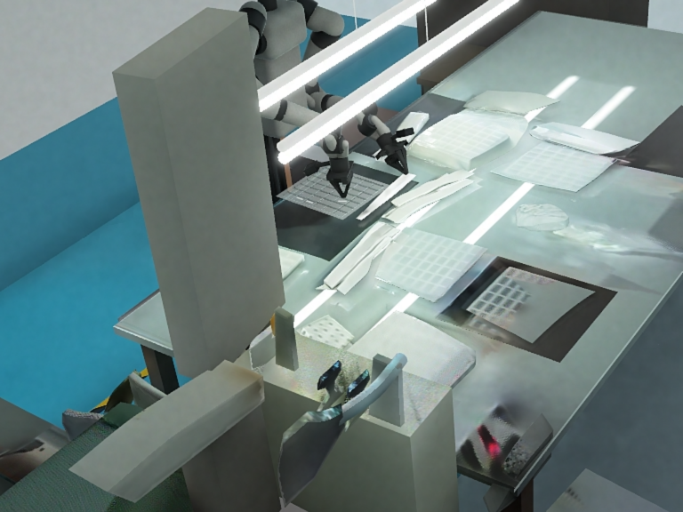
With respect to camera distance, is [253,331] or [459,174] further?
[459,174]

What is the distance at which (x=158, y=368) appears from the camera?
2916mm

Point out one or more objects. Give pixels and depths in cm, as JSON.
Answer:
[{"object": "pale square grid sheet", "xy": [552, 168], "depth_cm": 323.8}, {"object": "pale folded packet", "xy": [575, 141], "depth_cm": 336.3}]

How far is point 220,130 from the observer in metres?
1.88

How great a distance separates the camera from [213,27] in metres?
1.83

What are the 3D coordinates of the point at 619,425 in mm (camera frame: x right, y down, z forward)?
(895, 546, 3366)

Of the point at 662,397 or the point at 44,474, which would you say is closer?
the point at 44,474

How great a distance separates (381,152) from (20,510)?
5.194 ft

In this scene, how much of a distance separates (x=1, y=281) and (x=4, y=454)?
1.73 m

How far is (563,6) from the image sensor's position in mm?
4596

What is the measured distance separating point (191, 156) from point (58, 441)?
1395 mm

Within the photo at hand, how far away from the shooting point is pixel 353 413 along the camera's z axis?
186.8 centimetres

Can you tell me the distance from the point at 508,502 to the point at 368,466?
0.33 m

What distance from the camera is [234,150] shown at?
1.94 meters

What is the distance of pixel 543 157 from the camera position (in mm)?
3299

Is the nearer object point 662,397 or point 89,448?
point 89,448

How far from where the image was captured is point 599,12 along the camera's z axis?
4.50 metres

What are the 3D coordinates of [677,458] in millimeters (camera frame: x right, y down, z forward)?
(1036, 624, 3222)
